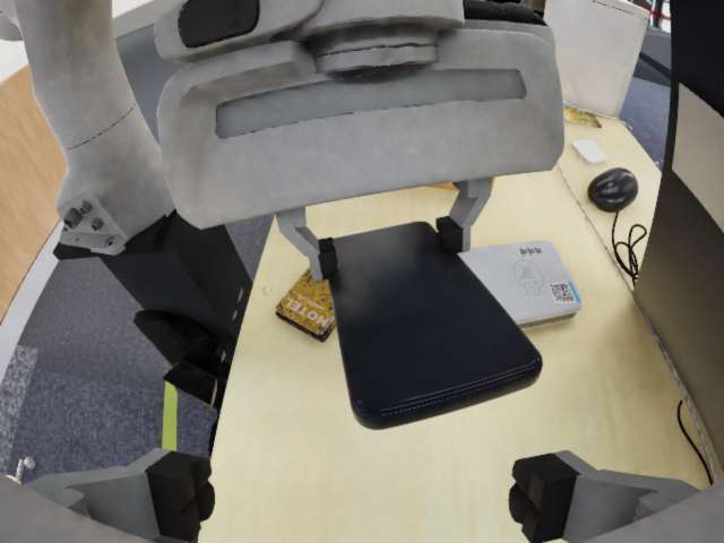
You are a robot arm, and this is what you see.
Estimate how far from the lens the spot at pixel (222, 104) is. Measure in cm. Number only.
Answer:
13.0
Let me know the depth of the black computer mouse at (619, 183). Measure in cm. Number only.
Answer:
37.0
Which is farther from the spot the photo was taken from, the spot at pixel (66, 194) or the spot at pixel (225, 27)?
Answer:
spot at pixel (66, 194)
